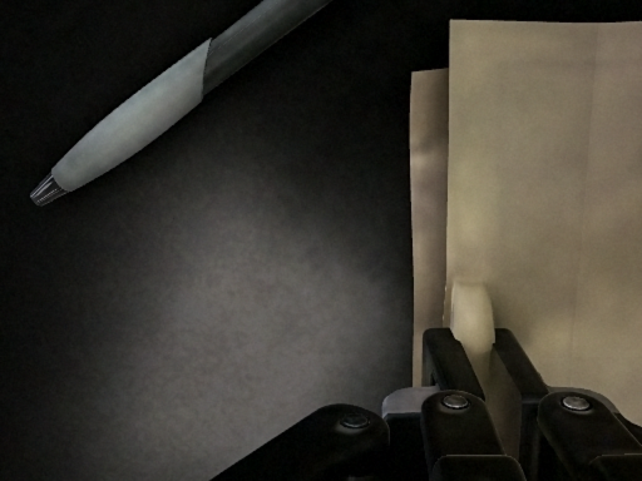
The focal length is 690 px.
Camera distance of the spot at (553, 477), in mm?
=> Around 120 mm
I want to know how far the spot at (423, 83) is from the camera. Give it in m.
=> Around 0.156 m
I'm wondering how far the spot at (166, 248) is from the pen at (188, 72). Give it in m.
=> Around 0.046 m
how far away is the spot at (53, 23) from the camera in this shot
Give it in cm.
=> Around 16.1 cm
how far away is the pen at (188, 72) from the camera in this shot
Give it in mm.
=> Around 153 mm
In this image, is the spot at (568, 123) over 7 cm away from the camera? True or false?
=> True
